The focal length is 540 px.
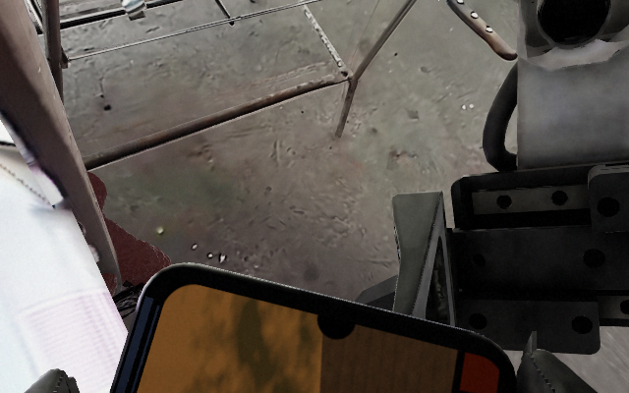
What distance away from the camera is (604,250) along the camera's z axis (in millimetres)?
195

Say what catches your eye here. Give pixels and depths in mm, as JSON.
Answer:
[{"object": "knife", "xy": [490, 40], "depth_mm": 721}, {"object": "metal rack", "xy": [52, 20], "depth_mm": 475}]

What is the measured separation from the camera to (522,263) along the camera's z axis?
20.9 centimetres

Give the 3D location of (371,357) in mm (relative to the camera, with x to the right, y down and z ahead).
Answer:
(10, 29, 99)

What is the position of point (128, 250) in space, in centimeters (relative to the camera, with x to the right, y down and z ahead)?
(-13.1, 3.8, 38.4)

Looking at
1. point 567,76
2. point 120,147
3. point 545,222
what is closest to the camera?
point 567,76

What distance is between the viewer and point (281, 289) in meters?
0.103

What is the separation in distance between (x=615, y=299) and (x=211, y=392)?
0.552 feet

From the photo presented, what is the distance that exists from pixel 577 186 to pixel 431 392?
13.5 centimetres

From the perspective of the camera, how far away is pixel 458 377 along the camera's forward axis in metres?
0.098

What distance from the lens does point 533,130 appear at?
208 mm

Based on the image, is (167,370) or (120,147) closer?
(167,370)

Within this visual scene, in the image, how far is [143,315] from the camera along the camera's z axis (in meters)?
0.102

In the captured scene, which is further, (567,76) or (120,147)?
(120,147)

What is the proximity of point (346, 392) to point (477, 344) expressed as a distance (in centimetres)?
2.5

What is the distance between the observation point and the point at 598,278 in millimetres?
198

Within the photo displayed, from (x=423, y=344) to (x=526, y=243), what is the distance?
0.123m

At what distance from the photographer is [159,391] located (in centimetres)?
9.9
